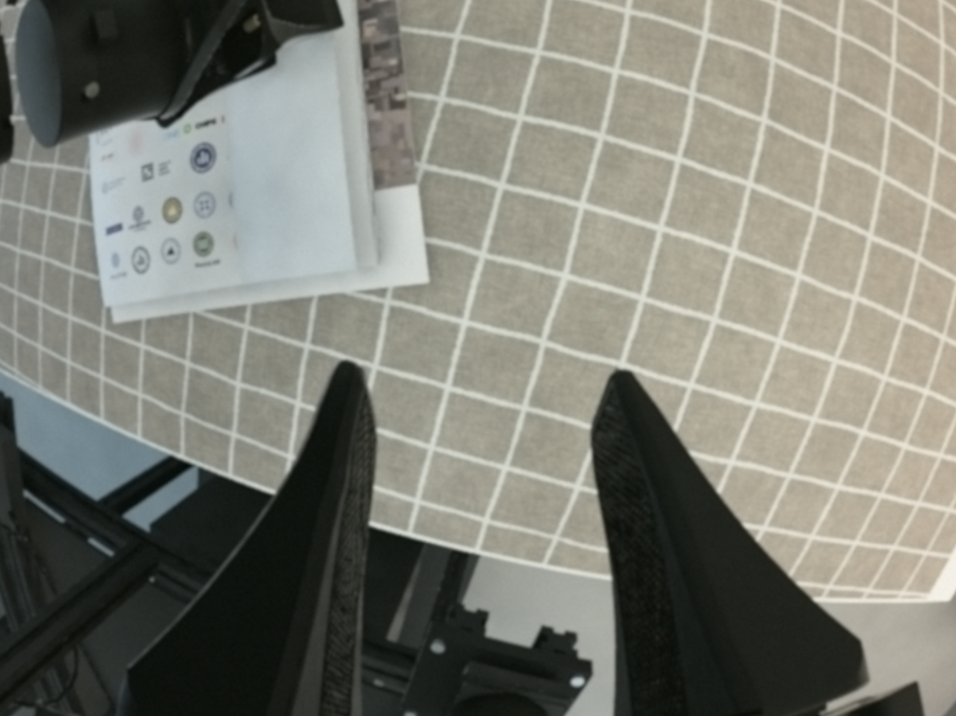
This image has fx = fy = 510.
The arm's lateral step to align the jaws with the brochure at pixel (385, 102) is 4 cm left.
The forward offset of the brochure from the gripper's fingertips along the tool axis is 21 cm.
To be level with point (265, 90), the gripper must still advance 20 cm.
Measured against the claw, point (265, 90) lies left.
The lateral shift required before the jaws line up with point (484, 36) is 1 cm right.
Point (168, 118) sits 20 cm from the gripper's fingertips.
